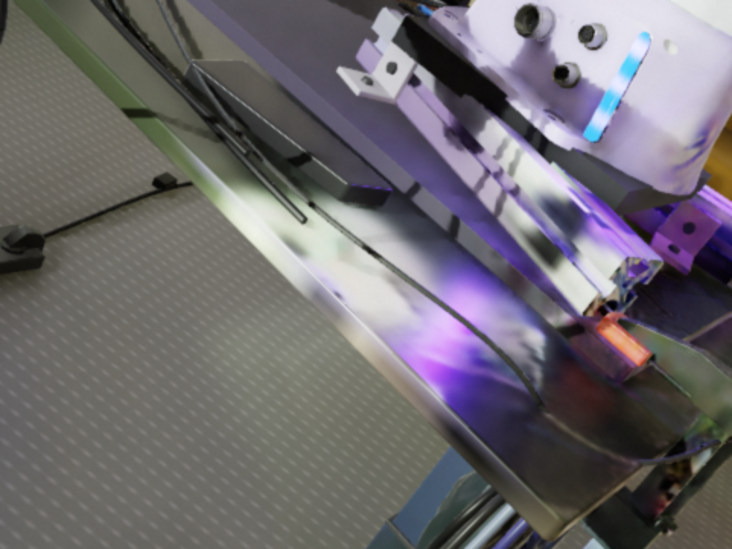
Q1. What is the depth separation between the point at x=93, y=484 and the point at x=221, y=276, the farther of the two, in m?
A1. 0.55 m.

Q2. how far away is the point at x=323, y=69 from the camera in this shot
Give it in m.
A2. 0.75 m.

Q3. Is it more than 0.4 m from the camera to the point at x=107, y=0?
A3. Yes.

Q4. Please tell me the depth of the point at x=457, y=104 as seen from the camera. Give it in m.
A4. 0.71 m.

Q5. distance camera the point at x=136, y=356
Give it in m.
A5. 1.59 m.

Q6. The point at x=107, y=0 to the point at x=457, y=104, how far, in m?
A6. 0.25 m.

